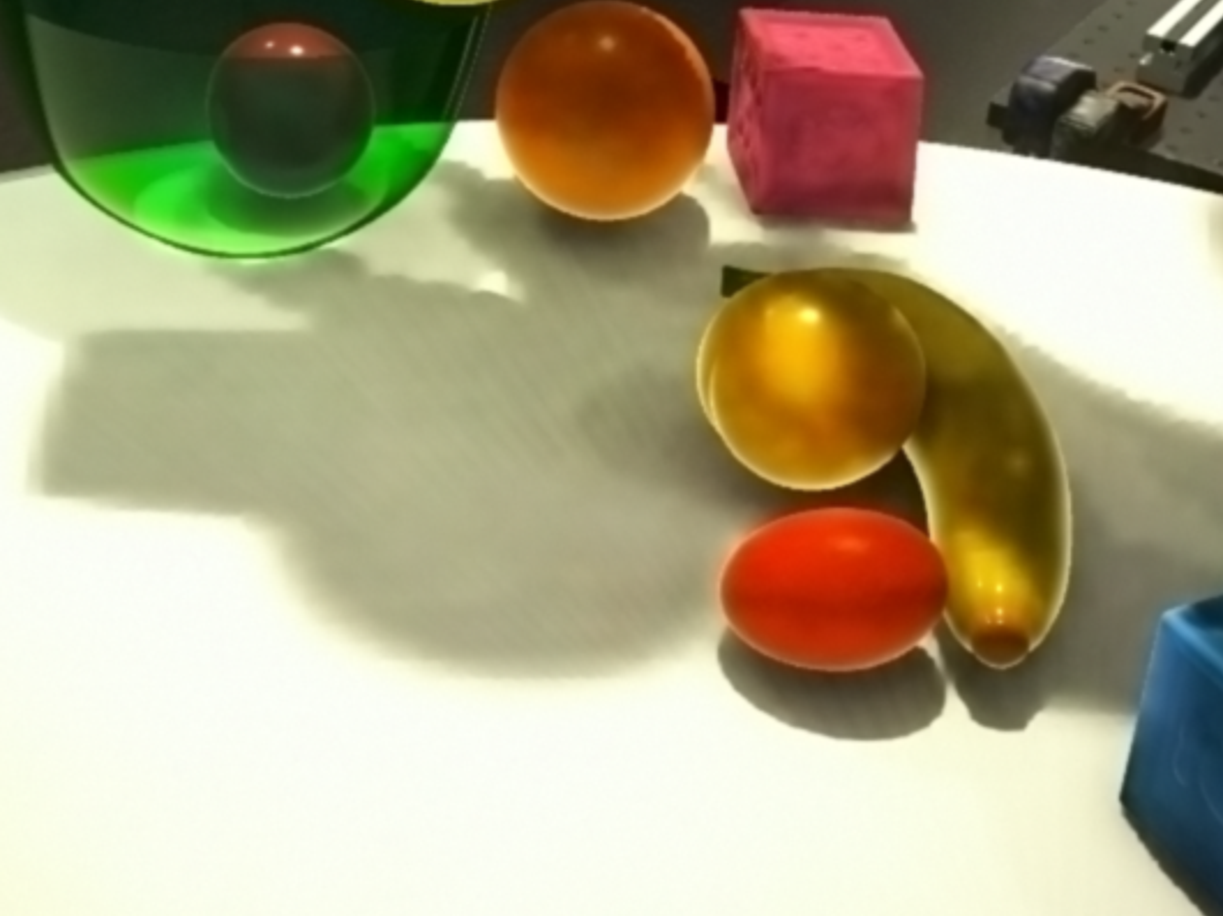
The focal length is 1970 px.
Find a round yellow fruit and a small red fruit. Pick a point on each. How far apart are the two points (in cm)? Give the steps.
Round yellow fruit: pixel (827, 386), depth ≈ 50.1 cm
Small red fruit: pixel (887, 598), depth ≈ 44.4 cm
Offset across the image ≈ 4.8 cm
Depth offset = 50.1 - 44.4 = 5.7 cm
Straight-line distance = sqrt(offset across the image^2 + depth offset^2) = sqrt(4.8^2 + 5.7^2) = 7.5 cm
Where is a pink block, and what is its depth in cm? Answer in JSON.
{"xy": [852, 104], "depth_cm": 66.6}
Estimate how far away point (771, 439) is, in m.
0.506
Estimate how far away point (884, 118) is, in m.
0.670
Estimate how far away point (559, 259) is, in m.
0.630
